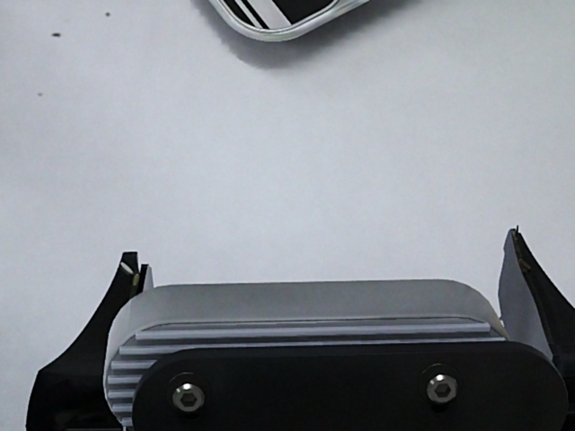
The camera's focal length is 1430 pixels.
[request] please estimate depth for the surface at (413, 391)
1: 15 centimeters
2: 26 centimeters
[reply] 2
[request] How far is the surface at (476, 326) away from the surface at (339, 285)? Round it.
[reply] 3 centimeters
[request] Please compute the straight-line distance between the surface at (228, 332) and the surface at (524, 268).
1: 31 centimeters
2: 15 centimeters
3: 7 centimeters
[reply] 2
